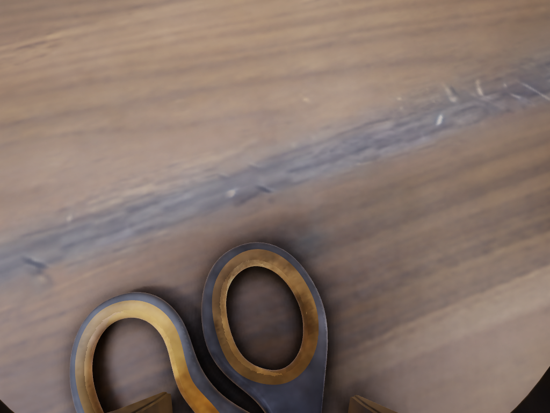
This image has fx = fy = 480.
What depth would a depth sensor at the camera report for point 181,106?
0.200 metres.
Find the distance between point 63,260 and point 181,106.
0.077 metres.
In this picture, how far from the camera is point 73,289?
0.170 metres.
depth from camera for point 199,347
0.165 metres.
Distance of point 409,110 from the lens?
0.206 metres.
